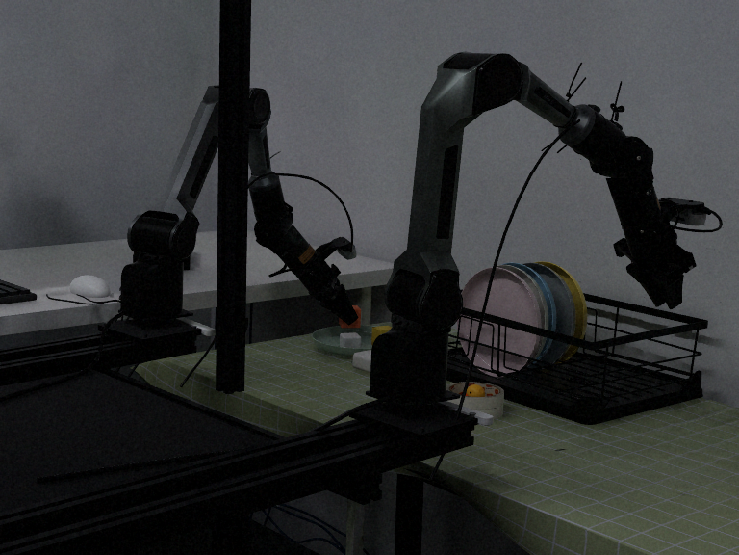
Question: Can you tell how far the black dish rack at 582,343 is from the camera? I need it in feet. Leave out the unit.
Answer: 6.3

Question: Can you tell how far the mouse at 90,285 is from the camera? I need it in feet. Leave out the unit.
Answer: 7.5

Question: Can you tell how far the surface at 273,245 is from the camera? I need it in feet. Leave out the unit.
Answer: 7.5

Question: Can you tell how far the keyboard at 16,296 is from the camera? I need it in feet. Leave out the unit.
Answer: 7.3

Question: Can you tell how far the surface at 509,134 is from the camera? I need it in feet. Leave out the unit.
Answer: 8.0

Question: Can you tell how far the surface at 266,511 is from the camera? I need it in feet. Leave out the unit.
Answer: 10.4

